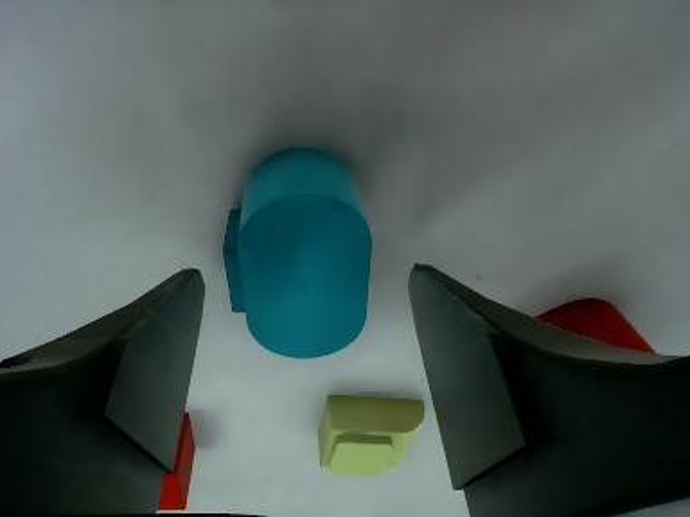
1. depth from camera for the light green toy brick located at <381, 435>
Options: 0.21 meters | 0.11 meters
0.21 meters
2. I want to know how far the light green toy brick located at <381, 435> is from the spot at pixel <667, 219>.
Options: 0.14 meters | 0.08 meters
0.14 meters
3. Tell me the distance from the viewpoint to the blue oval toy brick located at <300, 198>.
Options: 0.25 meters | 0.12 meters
0.12 meters
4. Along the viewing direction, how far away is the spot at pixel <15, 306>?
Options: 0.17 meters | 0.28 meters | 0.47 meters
0.17 meters
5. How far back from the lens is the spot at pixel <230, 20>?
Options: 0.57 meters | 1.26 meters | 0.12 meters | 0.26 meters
0.12 meters
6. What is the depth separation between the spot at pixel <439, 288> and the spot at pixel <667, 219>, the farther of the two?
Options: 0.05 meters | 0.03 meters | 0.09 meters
0.05 meters
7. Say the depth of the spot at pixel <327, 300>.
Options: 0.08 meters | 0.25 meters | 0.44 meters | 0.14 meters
0.14 meters
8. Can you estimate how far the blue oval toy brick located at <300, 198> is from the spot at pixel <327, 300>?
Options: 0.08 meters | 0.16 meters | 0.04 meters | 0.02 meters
0.04 meters
